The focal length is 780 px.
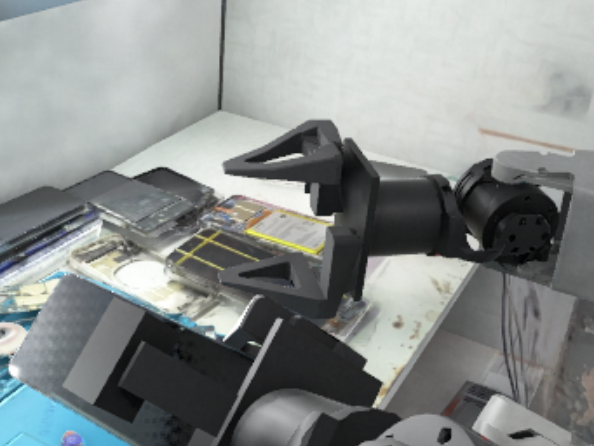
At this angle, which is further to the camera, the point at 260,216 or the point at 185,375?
the point at 260,216

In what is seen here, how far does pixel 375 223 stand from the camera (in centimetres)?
55.2

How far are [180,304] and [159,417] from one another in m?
0.279

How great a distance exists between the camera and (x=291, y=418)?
1.029 ft

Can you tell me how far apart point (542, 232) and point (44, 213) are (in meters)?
0.478

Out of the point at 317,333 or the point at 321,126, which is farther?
the point at 321,126

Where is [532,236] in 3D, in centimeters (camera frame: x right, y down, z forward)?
(17.1, 1.0, 57.6)

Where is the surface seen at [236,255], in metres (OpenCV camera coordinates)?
(-0.060, 0.032, 0.757)

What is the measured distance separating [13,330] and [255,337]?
338 millimetres

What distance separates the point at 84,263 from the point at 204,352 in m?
0.340

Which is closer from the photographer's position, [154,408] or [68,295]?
[154,408]

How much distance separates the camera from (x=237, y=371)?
1.442 feet

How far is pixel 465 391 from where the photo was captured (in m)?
0.945

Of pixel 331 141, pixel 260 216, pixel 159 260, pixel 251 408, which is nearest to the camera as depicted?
pixel 251 408

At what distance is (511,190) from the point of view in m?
0.576

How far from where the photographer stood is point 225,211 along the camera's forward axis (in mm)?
846

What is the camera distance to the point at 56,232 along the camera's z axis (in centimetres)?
77.0

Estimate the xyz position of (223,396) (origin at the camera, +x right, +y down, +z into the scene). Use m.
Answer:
(-0.031, 0.073, 0.322)

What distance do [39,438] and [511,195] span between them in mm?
389

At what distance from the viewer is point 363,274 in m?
0.564

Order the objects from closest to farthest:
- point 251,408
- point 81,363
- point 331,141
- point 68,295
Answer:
1. point 81,363
2. point 251,408
3. point 68,295
4. point 331,141

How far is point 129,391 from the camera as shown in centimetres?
30.3

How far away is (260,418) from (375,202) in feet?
0.782
